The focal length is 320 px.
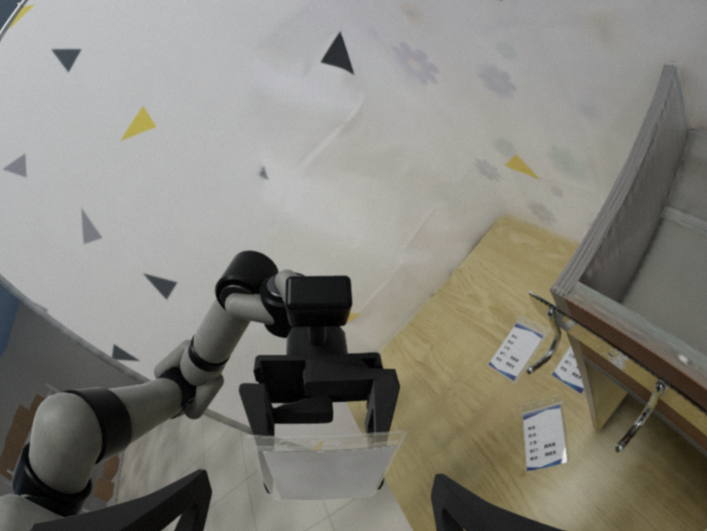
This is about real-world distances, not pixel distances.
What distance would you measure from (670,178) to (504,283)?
49.6cm

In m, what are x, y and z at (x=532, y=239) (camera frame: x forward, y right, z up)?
(0.652, 0.405, 0.058)

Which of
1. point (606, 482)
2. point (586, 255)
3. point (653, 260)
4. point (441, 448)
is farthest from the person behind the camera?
point (441, 448)

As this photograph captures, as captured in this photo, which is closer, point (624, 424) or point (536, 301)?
point (536, 301)

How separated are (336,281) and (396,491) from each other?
0.53 m

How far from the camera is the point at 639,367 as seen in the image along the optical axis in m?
0.11

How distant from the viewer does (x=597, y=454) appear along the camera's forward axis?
32.5 cm

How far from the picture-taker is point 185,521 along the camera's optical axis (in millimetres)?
80

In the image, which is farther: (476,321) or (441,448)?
(476,321)

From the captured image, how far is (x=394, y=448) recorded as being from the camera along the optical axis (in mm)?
146

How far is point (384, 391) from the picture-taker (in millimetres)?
223

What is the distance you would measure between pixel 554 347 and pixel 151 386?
49.3 cm

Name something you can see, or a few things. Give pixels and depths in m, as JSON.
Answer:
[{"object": "white id card", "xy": [299, 462], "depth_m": 0.146}]

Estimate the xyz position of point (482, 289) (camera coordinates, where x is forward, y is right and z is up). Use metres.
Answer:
(0.679, 0.287, -0.054)

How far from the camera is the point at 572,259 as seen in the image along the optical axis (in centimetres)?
14.7

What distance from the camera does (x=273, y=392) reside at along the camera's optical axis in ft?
0.86

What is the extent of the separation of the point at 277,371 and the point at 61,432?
0.751 feet

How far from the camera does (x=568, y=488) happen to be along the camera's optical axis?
0.32m
